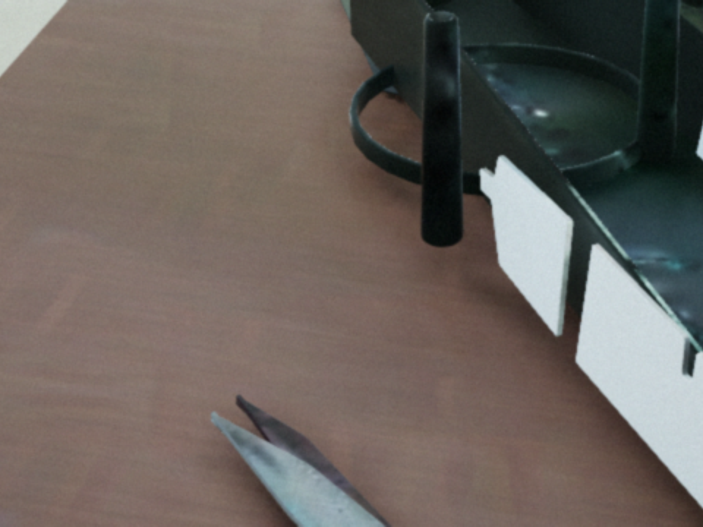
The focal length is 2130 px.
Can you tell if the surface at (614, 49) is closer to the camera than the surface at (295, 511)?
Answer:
no
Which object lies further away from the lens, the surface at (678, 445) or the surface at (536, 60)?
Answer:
the surface at (536, 60)
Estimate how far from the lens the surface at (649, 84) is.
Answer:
0.55 m
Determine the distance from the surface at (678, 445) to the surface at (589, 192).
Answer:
0.13 m
